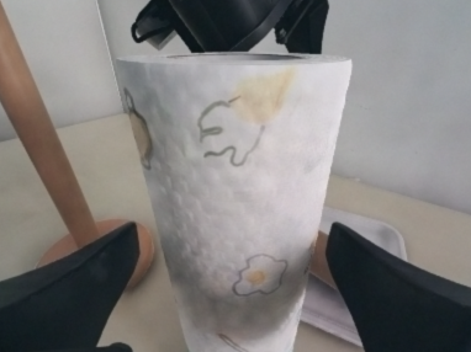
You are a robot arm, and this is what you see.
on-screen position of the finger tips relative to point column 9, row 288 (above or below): above
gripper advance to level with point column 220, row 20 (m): 0.063
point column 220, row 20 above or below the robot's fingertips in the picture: above
